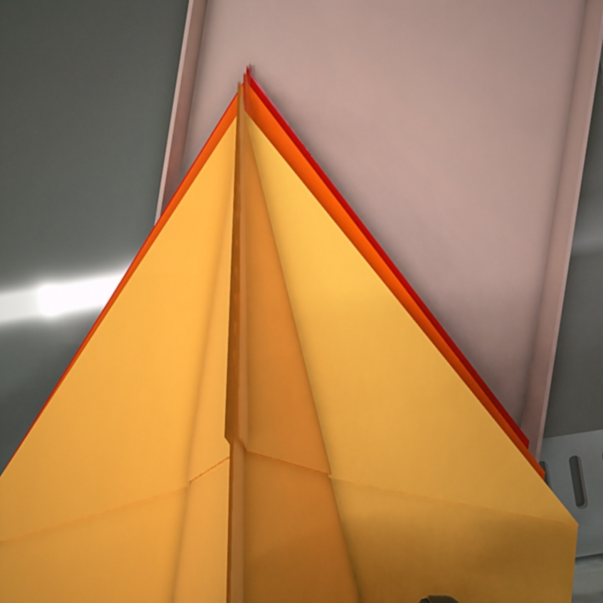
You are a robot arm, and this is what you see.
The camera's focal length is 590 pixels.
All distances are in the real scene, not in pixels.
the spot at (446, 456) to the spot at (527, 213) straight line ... 9.4 centimetres.
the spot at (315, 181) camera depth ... 16.6 centimetres.
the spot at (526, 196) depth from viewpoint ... 19.1 centimetres.
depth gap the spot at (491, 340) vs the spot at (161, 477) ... 4.8 centimetres.
